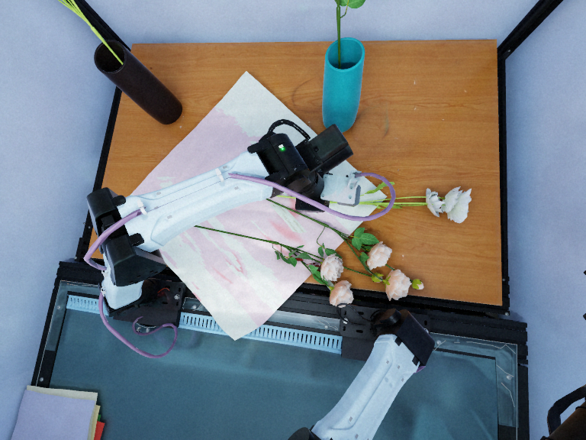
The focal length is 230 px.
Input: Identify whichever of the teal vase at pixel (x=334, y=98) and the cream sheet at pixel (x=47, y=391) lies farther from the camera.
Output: cream sheet
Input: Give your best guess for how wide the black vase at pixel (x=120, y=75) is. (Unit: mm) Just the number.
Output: 83
